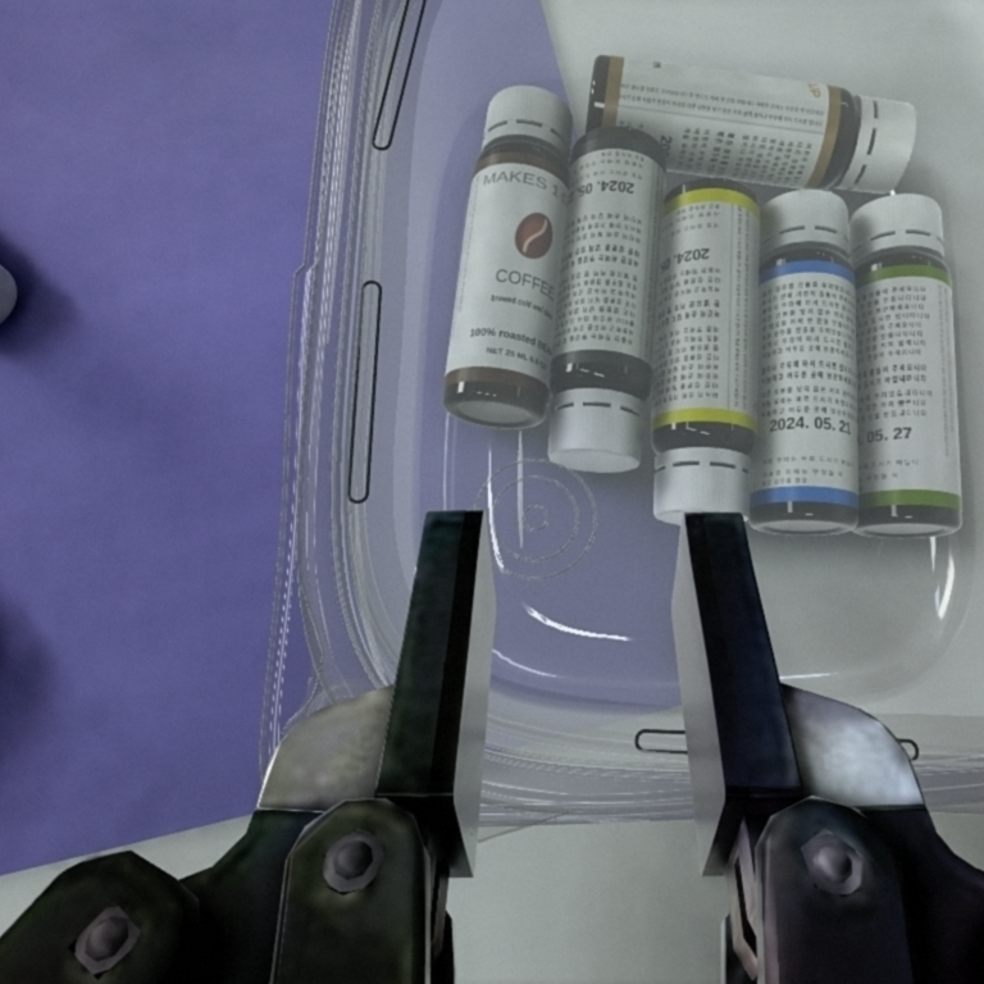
The point at x=255, y=203 left of the gripper?
(a) Yes
(b) No
Answer:
a
right shift needed to reach the point at x=121, y=443?
(a) Yes
(b) No
Answer:
b
gripper pushed 6.8 centimeters where it points... still short of the point at x=255, y=203?
(a) No
(b) Yes
Answer:
b
